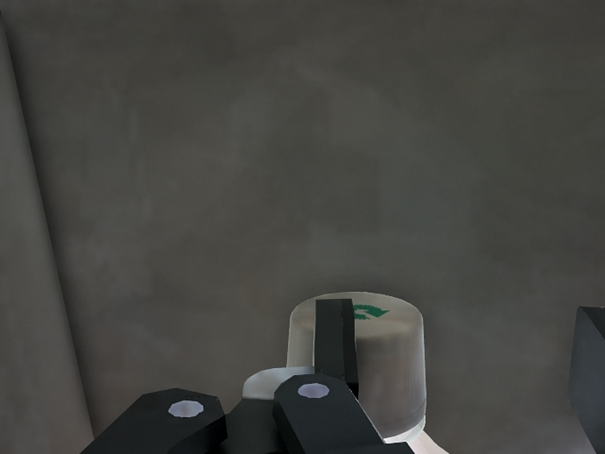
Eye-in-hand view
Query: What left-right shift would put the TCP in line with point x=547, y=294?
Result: 33 mm right
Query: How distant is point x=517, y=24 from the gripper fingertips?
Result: 85 mm
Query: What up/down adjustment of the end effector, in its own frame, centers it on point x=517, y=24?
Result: 62 mm up
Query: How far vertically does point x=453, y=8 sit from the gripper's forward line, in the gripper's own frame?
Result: 66 mm up
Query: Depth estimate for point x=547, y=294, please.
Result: 223 mm
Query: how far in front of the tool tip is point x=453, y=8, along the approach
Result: 54 mm
